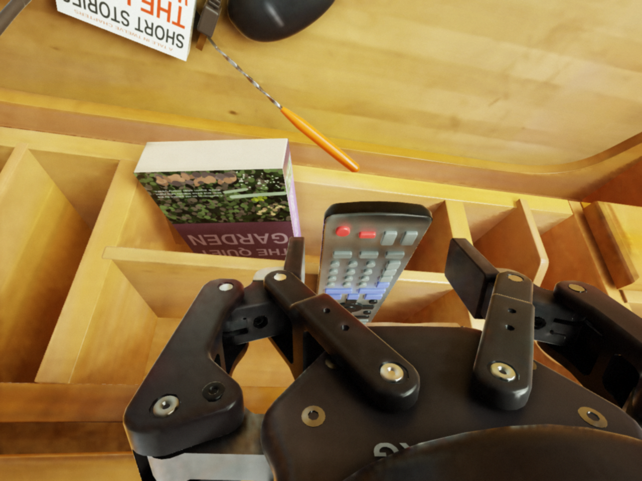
**Estimate the camera's range to the spot at pixel [476, 59].
[a] 35.3 cm
[b] 90.2 cm
[c] 56.4 cm
[d] 144.1 cm**
a

**Let me know the depth of the cable plug at [206, 18].
[a] 29.8 cm
[b] 19.8 cm**
a

**The spot at pixel [527, 159] to the spot at pixel [597, 52], how far?
[a] 15.9 cm
[b] 3.8 cm
[c] 7.7 cm
[d] 1.8 cm**
a

**Find out if the remote control at [368, 273] is farther than 8 cm from the camera
[a] Yes
[b] No**
a

**Could you check which is nearer to the camera, the spot at pixel [597, 52] or the spot at pixel [466, 223]?
[a] the spot at pixel [466, 223]
[b] the spot at pixel [597, 52]**
a

**Does the spot at pixel [527, 159] or the spot at pixel [469, 8] sit farther from the camera?
[a] the spot at pixel [527, 159]
[b] the spot at pixel [469, 8]**
a

**Estimate the camera's range to the spot at pixel [639, 86].
[a] 38.1 cm
[b] 18.9 cm**
a

